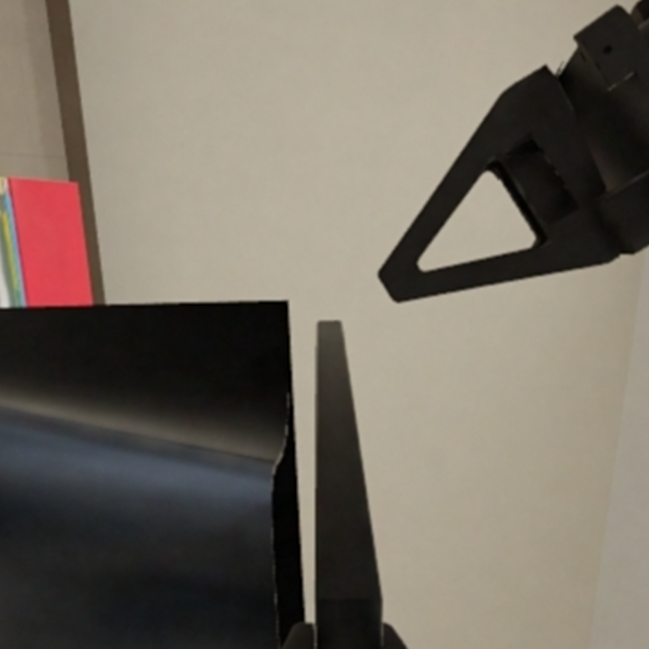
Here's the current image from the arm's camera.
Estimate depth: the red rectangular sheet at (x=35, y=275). 69.8 cm.
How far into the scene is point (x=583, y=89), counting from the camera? 24.2 cm.
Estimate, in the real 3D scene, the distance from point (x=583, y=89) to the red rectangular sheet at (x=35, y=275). 61.7 cm.
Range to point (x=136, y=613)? 12.8 cm.
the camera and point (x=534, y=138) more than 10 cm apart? Yes.
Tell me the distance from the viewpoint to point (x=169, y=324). 24.7 cm.
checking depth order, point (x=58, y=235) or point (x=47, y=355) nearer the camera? Point (x=47, y=355).
